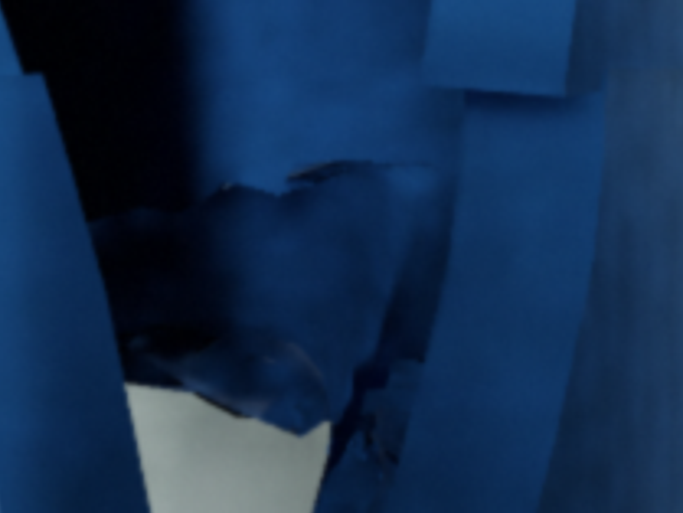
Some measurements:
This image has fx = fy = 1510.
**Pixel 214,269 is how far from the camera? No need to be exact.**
6 cm

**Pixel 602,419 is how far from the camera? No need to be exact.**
4 cm

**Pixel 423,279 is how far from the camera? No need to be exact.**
5 cm

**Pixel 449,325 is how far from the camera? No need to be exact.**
4 cm

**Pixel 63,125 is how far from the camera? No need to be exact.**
6 cm

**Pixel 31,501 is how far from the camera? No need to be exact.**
3 cm

